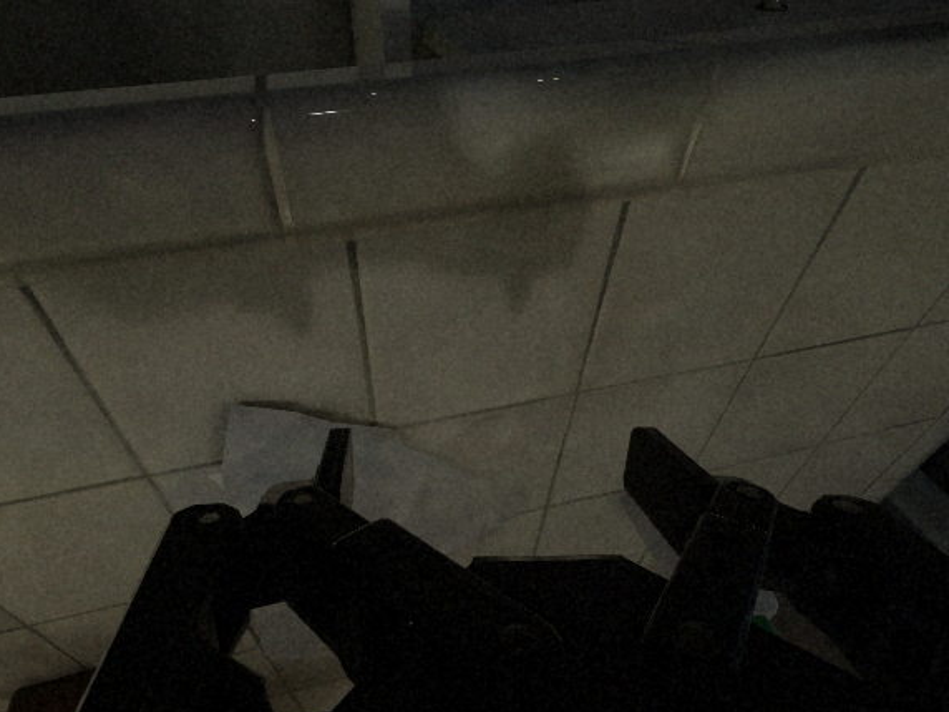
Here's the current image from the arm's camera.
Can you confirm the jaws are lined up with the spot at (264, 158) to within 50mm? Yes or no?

no

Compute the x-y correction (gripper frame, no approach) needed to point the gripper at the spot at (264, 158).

69mm left and 88mm up

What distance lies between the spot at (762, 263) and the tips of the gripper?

178mm

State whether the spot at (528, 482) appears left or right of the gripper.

right

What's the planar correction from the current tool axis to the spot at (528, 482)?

54mm right and 93mm down

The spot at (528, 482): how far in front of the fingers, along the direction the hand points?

130mm

